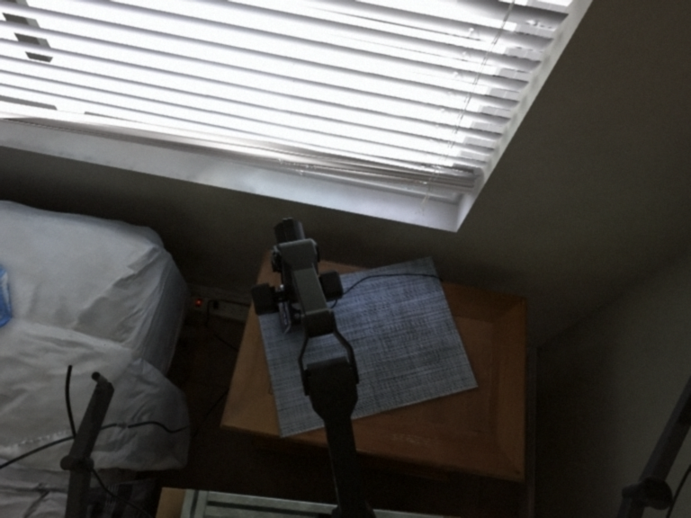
the point at (103, 433) observed depth = 108 cm.
nearer to lens (the point at (148, 485) / the point at (530, 187)) = The point at (530, 187).
the point at (476, 308)-the point at (403, 84) closer to camera = The point at (403, 84).
distance camera to the window blinds at (297, 153) = 112 cm.
point-to-point distance the point at (192, 189)–the window blinds at (297, 153) = 30 cm.
